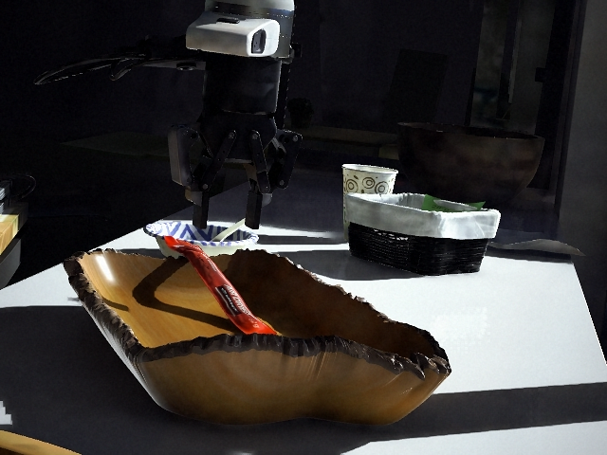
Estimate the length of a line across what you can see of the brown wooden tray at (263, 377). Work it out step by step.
Real size ≈ 26.3 cm
Opposite edges: (105, 336), (433, 336)
Size in pixels = 433 - 105 = 328 px
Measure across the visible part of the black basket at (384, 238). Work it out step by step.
Real size ≈ 20.4 cm
Opposite edges: (345, 218), (486, 248)
Size in pixels = √((486 - 345)² + (248 - 218)²) = 144 px
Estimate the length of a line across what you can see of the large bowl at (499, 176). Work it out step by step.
Real size ≈ 28.2 cm
Opposite edges: (398, 156), (534, 173)
Size in pixels = √((534 - 398)² + (173 - 156)²) = 137 px
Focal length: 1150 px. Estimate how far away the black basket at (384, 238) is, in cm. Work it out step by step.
Depth = focal length × real size / size in pixels = 1150 × 20.4 / 144 = 162.9 cm
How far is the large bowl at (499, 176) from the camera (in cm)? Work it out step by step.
Depth = focal length × real size / size in pixels = 1150 × 28.2 / 137 = 236.7 cm
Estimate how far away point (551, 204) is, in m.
2.556
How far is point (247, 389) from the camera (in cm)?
83.9
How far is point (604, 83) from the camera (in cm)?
234.8
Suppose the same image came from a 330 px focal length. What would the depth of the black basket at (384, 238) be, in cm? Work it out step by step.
Depth = focal length × real size / size in pixels = 330 × 20.4 / 144 = 46.7 cm
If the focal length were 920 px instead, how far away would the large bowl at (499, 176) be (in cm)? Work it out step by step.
Depth = focal length × real size / size in pixels = 920 × 28.2 / 137 = 189.4 cm
